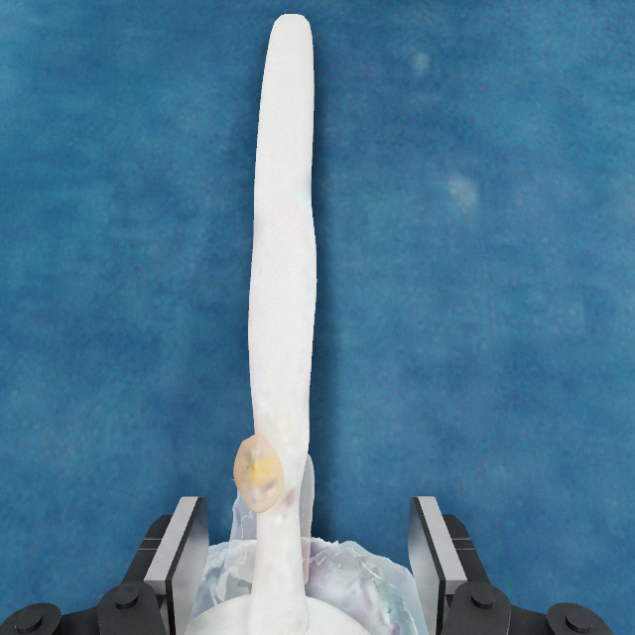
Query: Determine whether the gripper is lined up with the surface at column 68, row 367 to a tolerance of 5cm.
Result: no
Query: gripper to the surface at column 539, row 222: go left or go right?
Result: right
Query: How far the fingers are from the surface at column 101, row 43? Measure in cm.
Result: 22.9cm
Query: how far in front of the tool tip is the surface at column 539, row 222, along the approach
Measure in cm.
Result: 8.7cm
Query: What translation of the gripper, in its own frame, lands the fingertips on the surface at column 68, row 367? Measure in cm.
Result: left 9.5cm, then up 3.1cm, then forward 5.5cm
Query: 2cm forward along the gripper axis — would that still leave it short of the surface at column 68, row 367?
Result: yes
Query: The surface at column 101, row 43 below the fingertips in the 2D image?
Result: no
